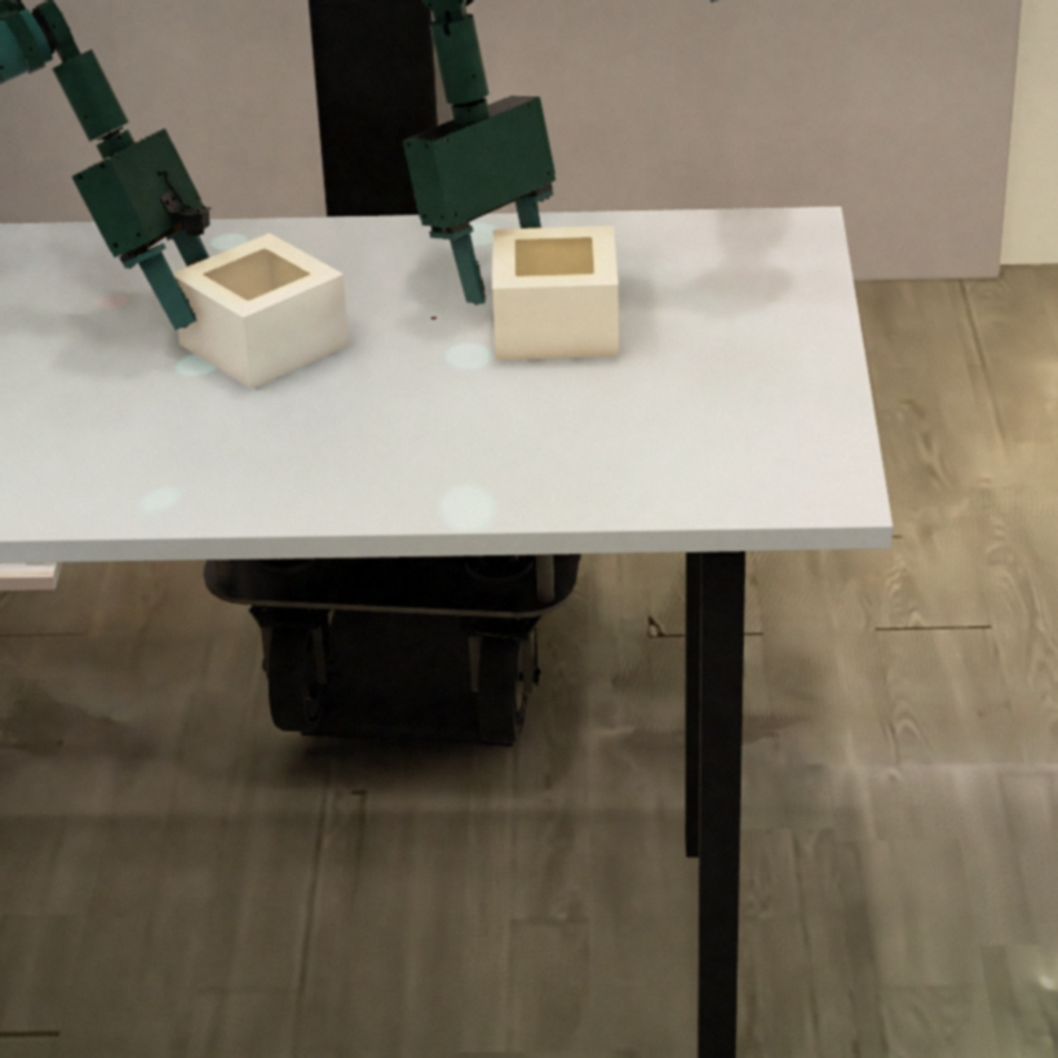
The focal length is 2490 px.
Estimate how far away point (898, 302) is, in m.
4.171
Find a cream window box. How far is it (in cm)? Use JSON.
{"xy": [256, 323], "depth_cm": 238.5}
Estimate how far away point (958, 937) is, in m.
2.931
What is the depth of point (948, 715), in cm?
327.0
